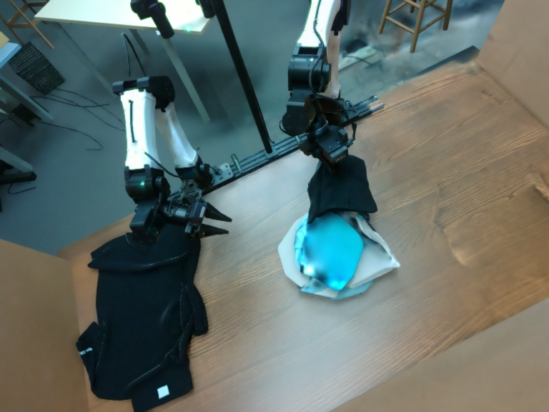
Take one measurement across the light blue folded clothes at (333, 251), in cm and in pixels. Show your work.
Physical span ≈ 19.2 cm
Edge pixels: (295, 231), (358, 264)
Apparent span = √((358 − 295)² + (264 − 231)²) = 71 px
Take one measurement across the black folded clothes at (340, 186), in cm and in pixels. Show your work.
Physical span ≈ 16.0 cm
Edge pixels: (308, 192), (368, 182)
Apparent span = √((368 − 308)² + (192 − 182)²) = 61 px
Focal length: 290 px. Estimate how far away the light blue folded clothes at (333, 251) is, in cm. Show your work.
Depth = focal length × physical span / apparent span = 290 × 19.2 / 71 = 78.4 cm
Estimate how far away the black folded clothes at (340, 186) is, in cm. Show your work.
Depth = focal length × physical span / apparent span = 290 × 16.0 / 61 = 76.1 cm
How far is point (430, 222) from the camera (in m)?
0.858
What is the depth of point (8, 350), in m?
0.693
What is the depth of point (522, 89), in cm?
94.4
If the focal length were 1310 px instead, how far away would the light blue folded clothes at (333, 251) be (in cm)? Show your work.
Depth = focal length × physical span / apparent span = 1310 × 19.2 / 71 = 354.3 cm
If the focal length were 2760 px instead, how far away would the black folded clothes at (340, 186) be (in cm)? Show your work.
Depth = focal length × physical span / apparent span = 2760 × 16.0 / 61 = 723.9 cm
